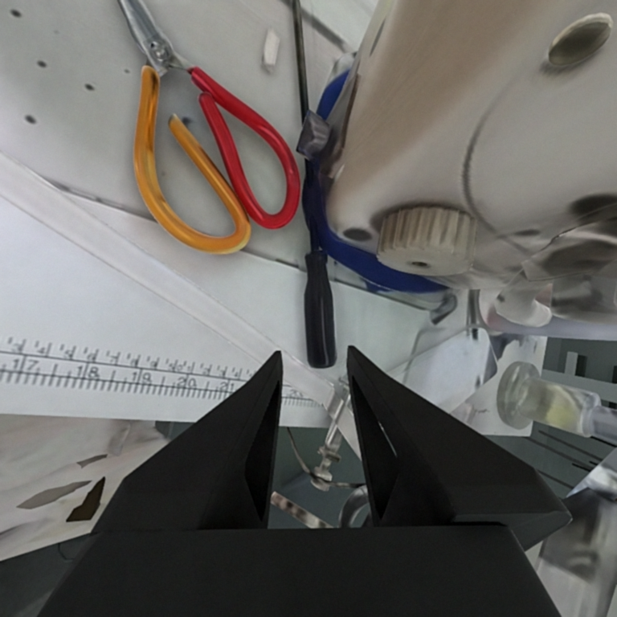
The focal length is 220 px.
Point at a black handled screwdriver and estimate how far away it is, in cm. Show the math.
Location: (323, 313)
Opposite edges: (314, 217), (322, 368)
Apparent span = √((322 − 314)² + (368 − 217)²) = 151 px
True span ≈ 10.9 cm
Distance from the camera = focal length × true span / apparent span = 220 × 10.9 / 151 = 15.9 cm
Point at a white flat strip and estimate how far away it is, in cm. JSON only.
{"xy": [124, 252], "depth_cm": 12.8}
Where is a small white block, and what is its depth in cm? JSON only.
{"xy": [274, 40], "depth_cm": 15.6}
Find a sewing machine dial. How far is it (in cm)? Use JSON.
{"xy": [411, 238], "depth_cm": 9.5}
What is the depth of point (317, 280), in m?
0.16
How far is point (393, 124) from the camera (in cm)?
8.1
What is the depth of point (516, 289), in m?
0.13
